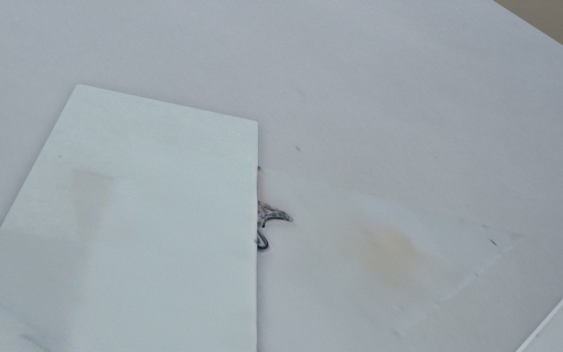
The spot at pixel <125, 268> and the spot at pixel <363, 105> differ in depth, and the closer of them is the spot at pixel <125, 268>.
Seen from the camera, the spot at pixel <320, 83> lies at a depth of 51.4 centimetres.
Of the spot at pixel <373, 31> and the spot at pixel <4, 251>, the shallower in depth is the spot at pixel <4, 251>.
